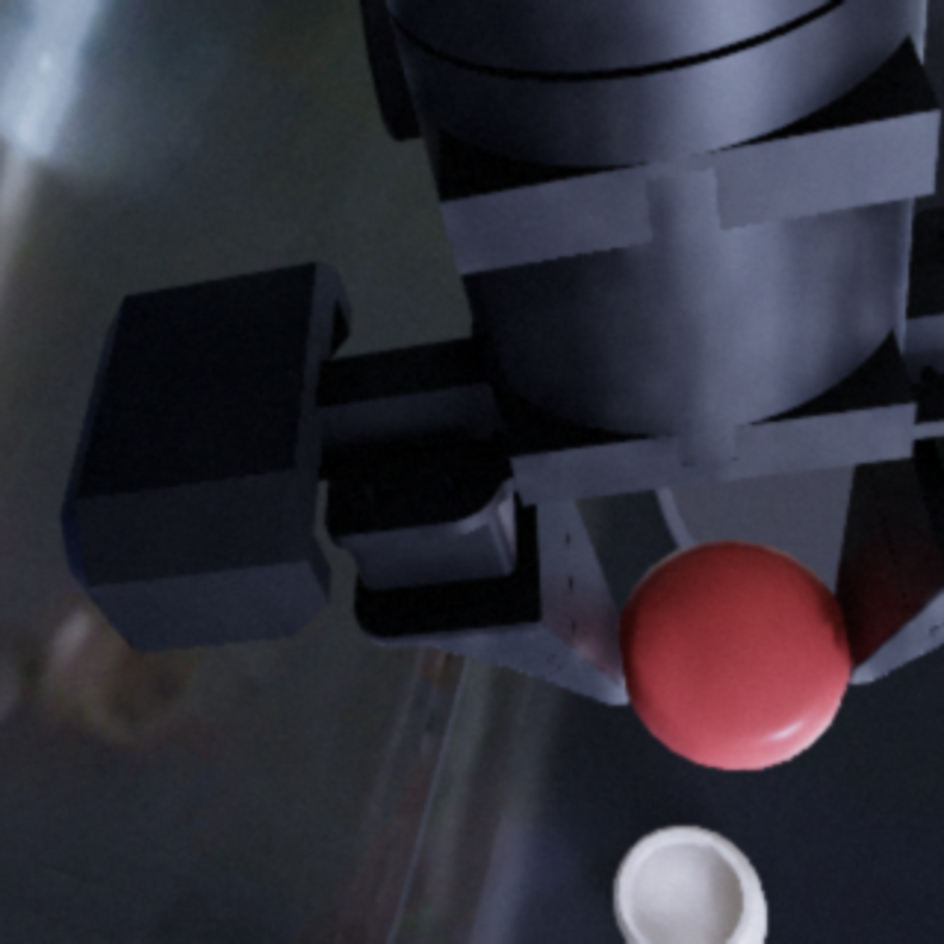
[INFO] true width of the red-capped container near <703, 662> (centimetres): 4.0
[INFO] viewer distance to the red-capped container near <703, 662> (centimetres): 23.2
